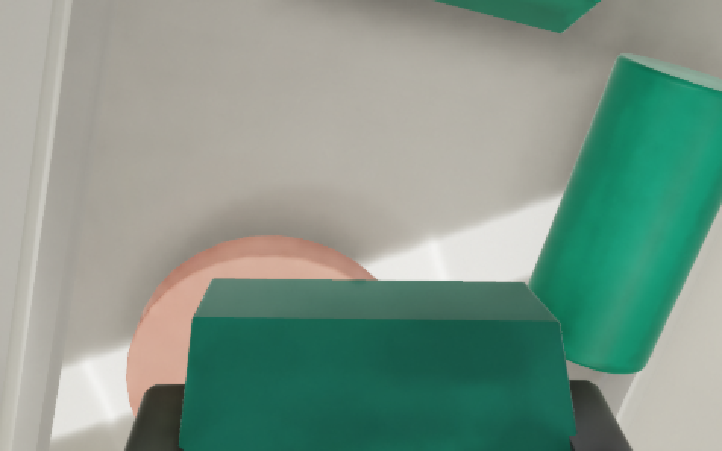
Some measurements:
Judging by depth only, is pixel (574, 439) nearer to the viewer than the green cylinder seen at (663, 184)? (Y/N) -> Y
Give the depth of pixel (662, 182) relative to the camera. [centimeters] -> I'd say 16.3 cm.
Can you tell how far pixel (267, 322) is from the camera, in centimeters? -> About 9.2 cm from the camera.
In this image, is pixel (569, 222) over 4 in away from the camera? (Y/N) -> Y
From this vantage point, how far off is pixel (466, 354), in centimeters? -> The camera is 9.1 cm from pixel (466, 354).
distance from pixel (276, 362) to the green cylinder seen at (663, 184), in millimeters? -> That's roughly 101 mm.
